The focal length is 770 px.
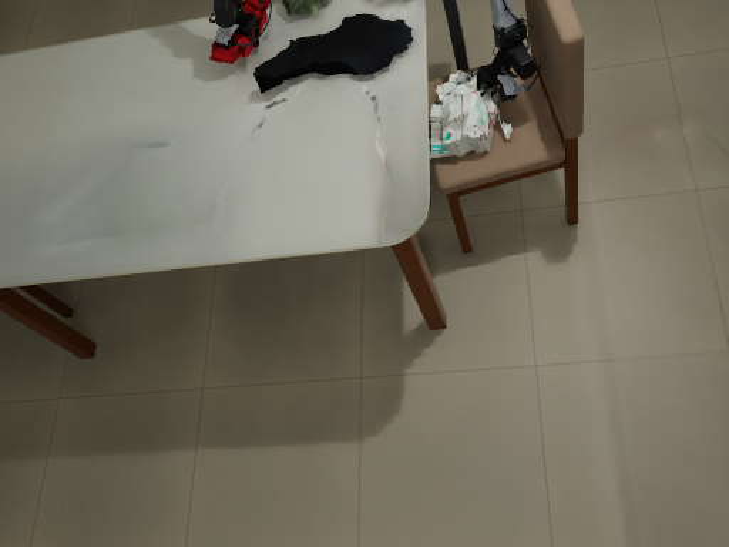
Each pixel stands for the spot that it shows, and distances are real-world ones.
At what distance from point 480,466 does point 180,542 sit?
1039 mm

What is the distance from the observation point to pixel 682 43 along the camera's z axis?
294.9 cm

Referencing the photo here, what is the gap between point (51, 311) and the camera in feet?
10.282

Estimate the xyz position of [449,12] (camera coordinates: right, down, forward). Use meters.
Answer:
(0.284, -0.877, 2.572)

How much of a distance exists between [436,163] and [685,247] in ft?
3.005

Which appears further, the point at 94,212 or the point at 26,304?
the point at 26,304

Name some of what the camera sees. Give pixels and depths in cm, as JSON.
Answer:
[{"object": "white patterned garment", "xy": [460, 108], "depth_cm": 235.4}, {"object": "black fabric", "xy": [342, 46], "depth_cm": 224.7}, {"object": "red cloth", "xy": [231, 56], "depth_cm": 229.8}]

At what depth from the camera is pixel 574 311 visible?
259.0 centimetres

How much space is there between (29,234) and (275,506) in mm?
1166

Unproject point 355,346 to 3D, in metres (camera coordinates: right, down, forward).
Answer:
(-0.033, 0.261, 2.732)

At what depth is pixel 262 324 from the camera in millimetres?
2865

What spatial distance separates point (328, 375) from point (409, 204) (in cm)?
92.3

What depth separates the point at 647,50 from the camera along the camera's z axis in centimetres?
297.5

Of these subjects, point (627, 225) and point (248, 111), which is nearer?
point (248, 111)

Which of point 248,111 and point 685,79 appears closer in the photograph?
point 248,111

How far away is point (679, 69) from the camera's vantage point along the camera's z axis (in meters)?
2.902

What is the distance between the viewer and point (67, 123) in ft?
8.037

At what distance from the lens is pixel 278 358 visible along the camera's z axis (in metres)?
2.787
